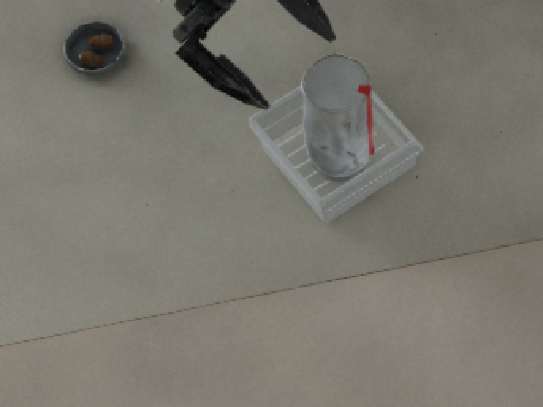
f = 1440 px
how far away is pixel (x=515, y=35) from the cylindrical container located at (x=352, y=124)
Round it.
0.21 m
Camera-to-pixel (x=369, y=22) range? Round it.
1.22 m
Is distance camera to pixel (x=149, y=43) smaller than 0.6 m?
No
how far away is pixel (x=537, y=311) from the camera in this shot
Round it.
1.07 m
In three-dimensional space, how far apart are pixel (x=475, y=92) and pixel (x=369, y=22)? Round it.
0.11 m
